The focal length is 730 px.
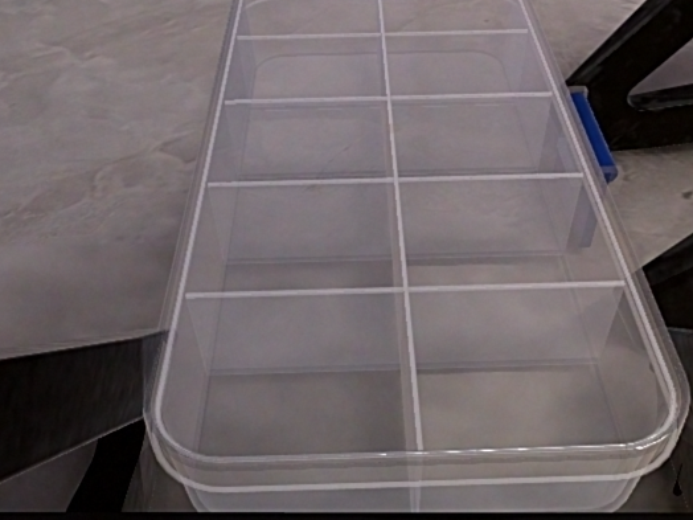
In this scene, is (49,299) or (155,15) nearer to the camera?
(49,299)

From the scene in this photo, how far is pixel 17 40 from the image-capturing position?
0.20 meters

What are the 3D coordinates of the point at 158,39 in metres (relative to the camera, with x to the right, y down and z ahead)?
(-0.051, -0.060, 0.200)

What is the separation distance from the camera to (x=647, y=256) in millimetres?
135

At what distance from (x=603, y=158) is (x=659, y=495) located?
0.05 meters

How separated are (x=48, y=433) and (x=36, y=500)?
0.153 feet

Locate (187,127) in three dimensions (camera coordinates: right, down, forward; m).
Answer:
(-0.037, -0.030, 0.169)

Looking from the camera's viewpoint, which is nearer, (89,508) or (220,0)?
(89,508)

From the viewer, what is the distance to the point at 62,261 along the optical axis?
0.14 metres

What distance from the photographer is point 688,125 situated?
15.0cm

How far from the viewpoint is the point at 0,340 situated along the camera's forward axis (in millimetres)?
127

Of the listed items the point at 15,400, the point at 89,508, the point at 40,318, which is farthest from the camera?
the point at 40,318

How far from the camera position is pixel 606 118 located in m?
0.15

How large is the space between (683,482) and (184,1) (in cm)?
18.3

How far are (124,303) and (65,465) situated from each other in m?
0.03

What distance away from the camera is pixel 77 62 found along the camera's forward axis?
0.630ft

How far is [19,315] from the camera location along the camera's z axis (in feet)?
0.43

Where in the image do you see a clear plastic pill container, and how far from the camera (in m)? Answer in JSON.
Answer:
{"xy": [386, 282], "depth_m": 0.100}
